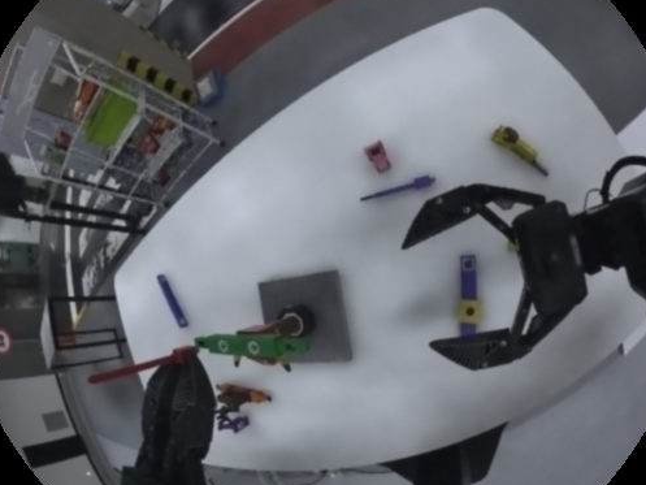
the rod located at column 178, row 358 or the red snack bag located at column 148, row 142 farther away: The red snack bag
distance camera to the spot at column 441, row 258: 29.3cm
proximity winner the green beam located at column 258, row 342 vs the green basket located at column 99, row 126: The green beam
distance from camera to the lion located at column 529, row 154: 23.2cm
the spot at column 445, row 412 range from camera: 26.8cm
estimated depth of the spot at column 426, row 320: 29.3cm
the spot at column 425, row 267 observed depth: 30.0cm
